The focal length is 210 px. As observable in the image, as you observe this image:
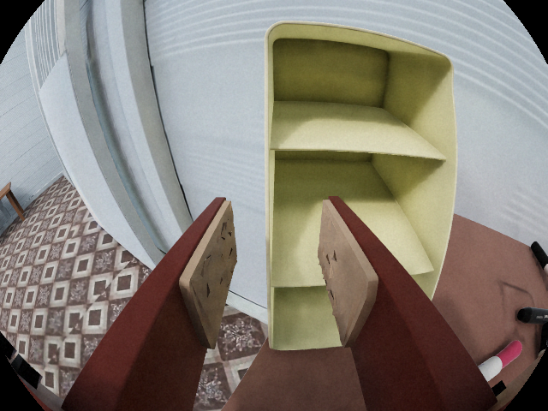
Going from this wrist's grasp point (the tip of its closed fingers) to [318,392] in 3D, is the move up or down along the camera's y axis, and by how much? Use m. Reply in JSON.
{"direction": "down", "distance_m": 0.097}

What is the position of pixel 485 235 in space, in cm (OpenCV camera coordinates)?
(25.1, 3.6, 16.0)

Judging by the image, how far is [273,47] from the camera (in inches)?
4.42

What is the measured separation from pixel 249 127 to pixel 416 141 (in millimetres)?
267

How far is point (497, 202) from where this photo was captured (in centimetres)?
18.3

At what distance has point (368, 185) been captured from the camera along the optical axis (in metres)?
0.143

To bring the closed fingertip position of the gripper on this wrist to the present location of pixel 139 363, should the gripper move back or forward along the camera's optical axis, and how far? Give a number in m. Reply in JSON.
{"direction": "back", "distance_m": 0.055}

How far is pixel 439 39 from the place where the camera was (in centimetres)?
12.5

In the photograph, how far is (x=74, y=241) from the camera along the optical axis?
107.9cm

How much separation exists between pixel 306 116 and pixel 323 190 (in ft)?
0.168

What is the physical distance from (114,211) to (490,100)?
1043 millimetres

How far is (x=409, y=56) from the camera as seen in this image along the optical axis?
0.086m

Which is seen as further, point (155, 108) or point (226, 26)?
point (155, 108)

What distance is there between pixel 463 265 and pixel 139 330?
0.764 feet

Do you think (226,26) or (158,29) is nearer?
(226,26)

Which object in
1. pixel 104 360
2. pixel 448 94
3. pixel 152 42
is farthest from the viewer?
pixel 152 42

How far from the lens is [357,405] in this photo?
0.248ft

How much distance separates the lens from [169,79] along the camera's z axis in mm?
315

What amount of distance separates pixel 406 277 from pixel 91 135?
0.721 metres

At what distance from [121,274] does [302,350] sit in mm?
1244

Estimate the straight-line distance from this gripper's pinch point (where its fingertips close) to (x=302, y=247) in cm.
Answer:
3.7

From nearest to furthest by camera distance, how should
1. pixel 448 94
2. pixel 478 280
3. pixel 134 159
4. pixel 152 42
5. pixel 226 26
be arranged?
pixel 448 94, pixel 478 280, pixel 226 26, pixel 152 42, pixel 134 159

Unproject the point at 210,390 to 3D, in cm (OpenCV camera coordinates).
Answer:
(-24.4, 71.0, 56.7)

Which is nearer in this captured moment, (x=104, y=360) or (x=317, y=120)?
(x=104, y=360)

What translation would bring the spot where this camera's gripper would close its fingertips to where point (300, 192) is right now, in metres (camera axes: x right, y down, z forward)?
(0.016, -0.017, 0.066)

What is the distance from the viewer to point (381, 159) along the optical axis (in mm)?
149

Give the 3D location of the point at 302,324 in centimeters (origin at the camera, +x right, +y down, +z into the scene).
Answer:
(1.8, 7.4, 11.7)
